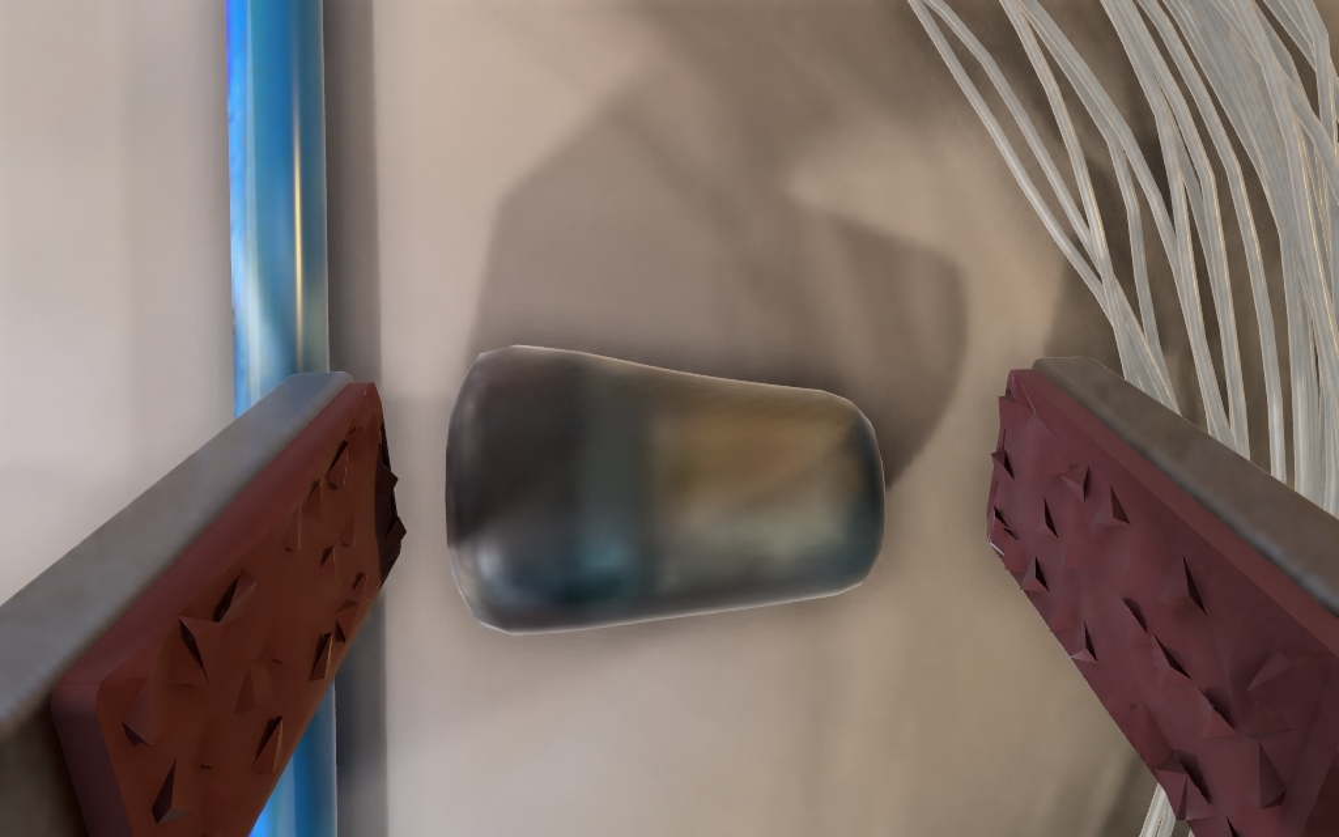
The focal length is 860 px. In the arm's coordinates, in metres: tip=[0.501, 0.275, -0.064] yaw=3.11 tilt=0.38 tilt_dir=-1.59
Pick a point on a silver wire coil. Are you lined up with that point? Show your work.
Silver wire coil: at (1113, 128)
Spot straight below the gripper: (689, 451)
Gap right in the picture ≈ 0.039 m
Gap up in the picture ≈ 0.029 m
Picture right, in the arm's axes = (cos(yaw), sin(yaw)) = (cos(3.11), sin(3.11)) = (-1.000, 0.032)
Picture up, in the arm's axes = (-sin(yaw), cos(yaw)) = (-0.032, -1.000)
Move = gap right × picture right + gap up × picture up = 0.039 × (-1.000, 0.032) + 0.029 × (-0.032, -1.000) = (-0.040, -0.028) m
Goal = tip + move = (0.501, 0.275) + (-0.040, -0.028) = (0.461, 0.247) m
Length of the move = √((-0.040)² + (-0.028)²) = 0.049 m
Lined up (within 0.02 m)? 0.049 ≥ 0.02, so no
